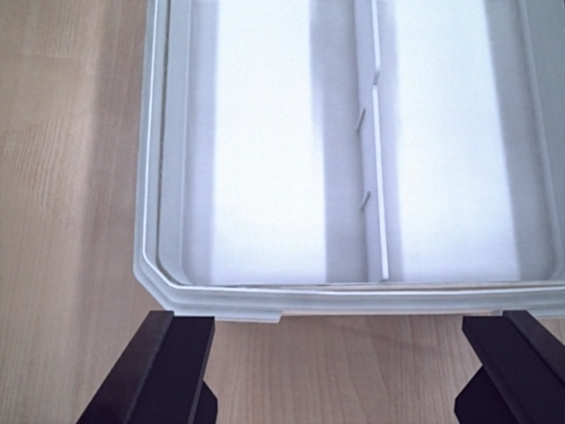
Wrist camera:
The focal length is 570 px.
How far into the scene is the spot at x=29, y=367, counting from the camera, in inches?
About 12.2 inches.
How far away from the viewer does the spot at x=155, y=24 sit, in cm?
Estimated at 20.7 centimeters.
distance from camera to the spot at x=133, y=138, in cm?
Roughly 34.7 centimeters from the viewpoint.
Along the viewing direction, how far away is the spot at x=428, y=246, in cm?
23.3 centimeters, roughly.
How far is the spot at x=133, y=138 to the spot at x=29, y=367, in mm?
Close to 143 millimeters.
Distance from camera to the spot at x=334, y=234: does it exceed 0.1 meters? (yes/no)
yes
